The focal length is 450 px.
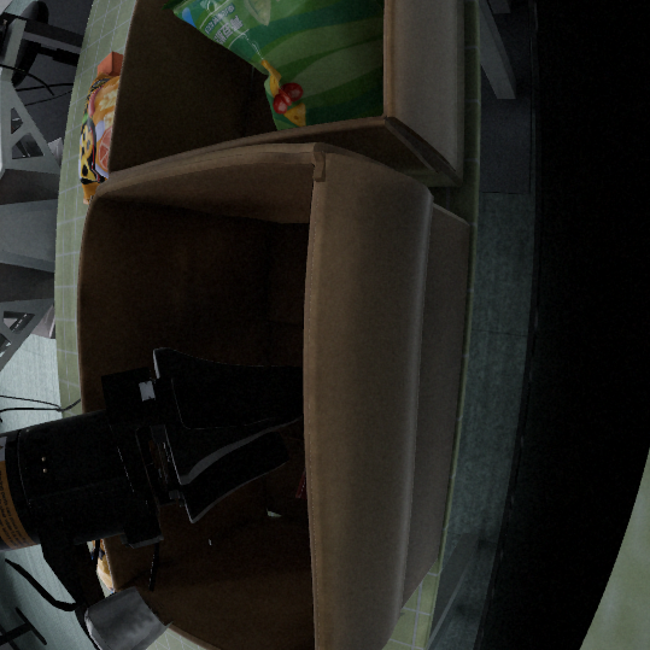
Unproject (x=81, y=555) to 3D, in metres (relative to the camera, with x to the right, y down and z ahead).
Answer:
(-0.121, 0.107, 0.178)

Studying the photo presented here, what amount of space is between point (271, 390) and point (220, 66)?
0.31 m

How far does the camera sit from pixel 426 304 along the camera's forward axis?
9.64 inches

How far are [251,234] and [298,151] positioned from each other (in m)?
0.21

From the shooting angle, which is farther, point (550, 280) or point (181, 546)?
point (550, 280)

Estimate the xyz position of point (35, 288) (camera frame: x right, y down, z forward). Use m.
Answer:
(-0.571, -0.081, 0.772)

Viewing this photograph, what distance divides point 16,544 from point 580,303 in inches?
37.20

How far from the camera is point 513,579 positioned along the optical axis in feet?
2.99

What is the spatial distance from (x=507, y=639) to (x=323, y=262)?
123.3 cm

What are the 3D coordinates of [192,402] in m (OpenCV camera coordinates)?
(-0.057, 0.032, 0.186)

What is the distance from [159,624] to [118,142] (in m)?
0.29

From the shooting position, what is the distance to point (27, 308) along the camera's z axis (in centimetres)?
74.2

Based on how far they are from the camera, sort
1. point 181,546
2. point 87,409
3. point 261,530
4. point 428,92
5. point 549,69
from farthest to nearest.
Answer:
point 549,69 → point 261,530 → point 181,546 → point 87,409 → point 428,92

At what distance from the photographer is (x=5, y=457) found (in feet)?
0.53

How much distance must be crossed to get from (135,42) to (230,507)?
0.39 metres

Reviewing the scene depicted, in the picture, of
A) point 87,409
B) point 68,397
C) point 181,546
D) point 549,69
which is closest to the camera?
point 87,409

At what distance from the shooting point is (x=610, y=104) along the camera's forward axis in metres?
0.74

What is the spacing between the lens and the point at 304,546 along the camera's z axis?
34.7 centimetres

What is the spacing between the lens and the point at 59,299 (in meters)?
0.61

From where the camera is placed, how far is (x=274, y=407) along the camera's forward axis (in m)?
0.20

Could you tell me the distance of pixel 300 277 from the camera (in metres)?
0.37

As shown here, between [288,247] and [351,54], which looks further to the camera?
[288,247]

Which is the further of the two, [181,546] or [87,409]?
[181,546]
